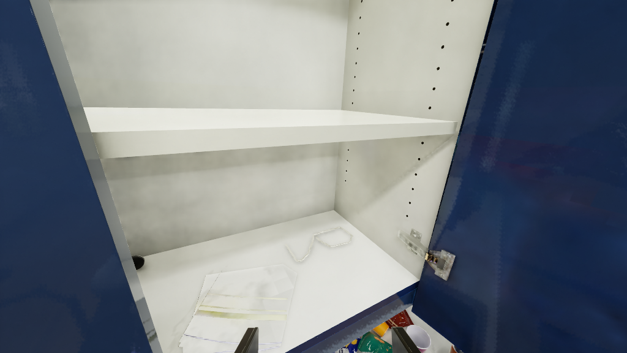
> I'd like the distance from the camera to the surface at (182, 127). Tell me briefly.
Roughly 180 mm.
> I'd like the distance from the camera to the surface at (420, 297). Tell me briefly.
Roughly 442 mm.
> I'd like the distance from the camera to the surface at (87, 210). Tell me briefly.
Roughly 136 mm.
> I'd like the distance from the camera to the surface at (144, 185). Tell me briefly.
Roughly 448 mm.
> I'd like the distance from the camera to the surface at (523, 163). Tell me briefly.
Roughly 281 mm.
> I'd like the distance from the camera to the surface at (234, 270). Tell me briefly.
Roughly 461 mm.
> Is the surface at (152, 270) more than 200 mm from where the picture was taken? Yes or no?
Yes.
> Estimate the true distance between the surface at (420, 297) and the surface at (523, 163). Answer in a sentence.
I get 319 mm.
